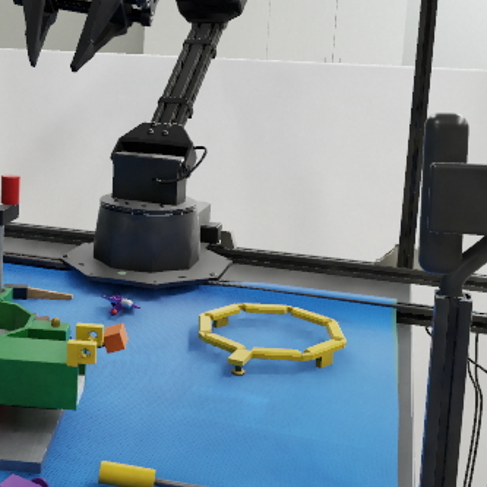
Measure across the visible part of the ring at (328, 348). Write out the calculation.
Actual size ≈ 13.6 cm
Edges: (206, 342), (340, 330)
Size in pixels = sqrt((340 - 206)^2 + (342 - 330)^2) = 135 px
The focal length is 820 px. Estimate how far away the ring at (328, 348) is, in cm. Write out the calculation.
Distance = focal length * actual size / size in pixels = 820 * 13.6 / 135 = 82.6 cm
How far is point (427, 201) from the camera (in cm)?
47.3
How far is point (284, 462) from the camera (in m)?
0.581
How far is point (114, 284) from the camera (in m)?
0.988
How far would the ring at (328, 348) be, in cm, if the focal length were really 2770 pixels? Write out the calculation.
Distance = focal length * actual size / size in pixels = 2770 * 13.6 / 135 = 279.1 cm
